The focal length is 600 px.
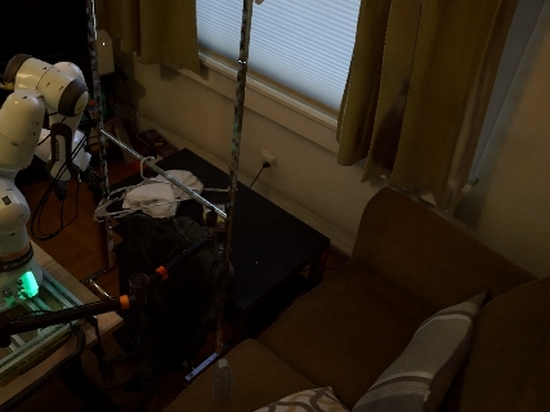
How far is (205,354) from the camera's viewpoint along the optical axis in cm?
259.5

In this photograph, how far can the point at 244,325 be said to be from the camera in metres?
2.28

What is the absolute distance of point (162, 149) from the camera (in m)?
3.60

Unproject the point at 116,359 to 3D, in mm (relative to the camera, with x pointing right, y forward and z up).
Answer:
(-665, 2505, -646)

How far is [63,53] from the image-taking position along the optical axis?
313.4cm

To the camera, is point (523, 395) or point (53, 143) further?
point (53, 143)

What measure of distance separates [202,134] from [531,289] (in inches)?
80.45

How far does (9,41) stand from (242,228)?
5.066 ft

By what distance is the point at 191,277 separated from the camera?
221.2 centimetres

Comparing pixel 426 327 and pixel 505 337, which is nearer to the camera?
pixel 505 337

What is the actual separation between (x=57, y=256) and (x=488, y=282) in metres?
2.00

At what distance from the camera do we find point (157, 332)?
235.3cm

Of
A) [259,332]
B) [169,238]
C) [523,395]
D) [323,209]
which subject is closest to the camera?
[523,395]

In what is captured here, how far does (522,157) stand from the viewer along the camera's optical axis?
229.4 centimetres

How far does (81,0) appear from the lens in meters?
3.01

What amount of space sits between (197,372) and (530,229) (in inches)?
57.46

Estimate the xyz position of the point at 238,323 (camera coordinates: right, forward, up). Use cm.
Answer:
(-13.9, 229.6, -45.4)
